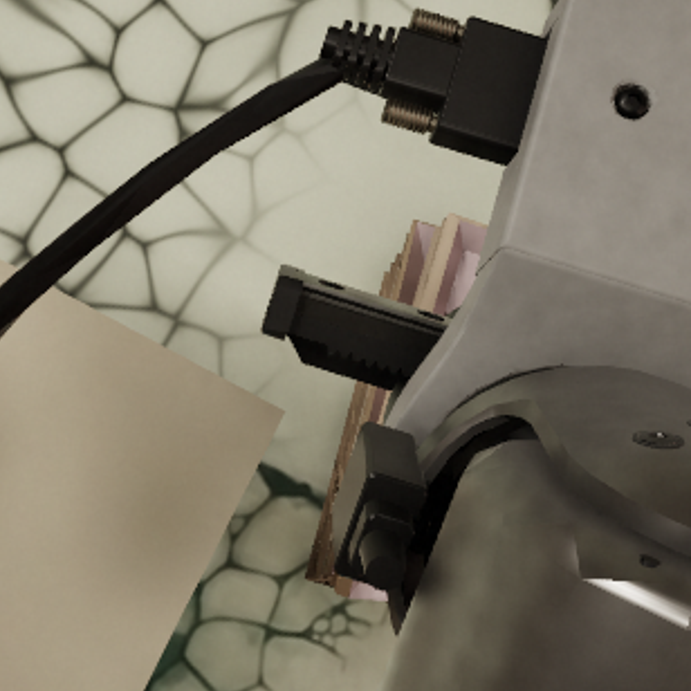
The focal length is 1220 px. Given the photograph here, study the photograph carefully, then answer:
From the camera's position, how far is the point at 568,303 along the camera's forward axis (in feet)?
0.68

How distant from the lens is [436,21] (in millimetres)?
220

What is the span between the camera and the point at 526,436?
0.19m

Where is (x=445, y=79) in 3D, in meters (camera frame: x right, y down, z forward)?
(0.016, -0.045, 0.216)

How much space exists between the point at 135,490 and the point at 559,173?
0.455ft

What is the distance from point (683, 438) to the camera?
155 millimetres

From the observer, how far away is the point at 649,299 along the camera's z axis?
20.4cm

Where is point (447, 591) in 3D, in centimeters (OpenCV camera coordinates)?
(1.2, 3.0, 15.0)

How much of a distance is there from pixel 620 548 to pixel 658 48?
4.22 inches

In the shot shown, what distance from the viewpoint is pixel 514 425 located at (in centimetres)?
19.0

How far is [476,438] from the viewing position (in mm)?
194

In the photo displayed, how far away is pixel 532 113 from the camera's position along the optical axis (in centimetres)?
21.1

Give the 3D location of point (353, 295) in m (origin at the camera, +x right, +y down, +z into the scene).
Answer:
(0.001, -0.009, 0.237)

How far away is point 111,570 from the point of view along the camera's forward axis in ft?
0.95
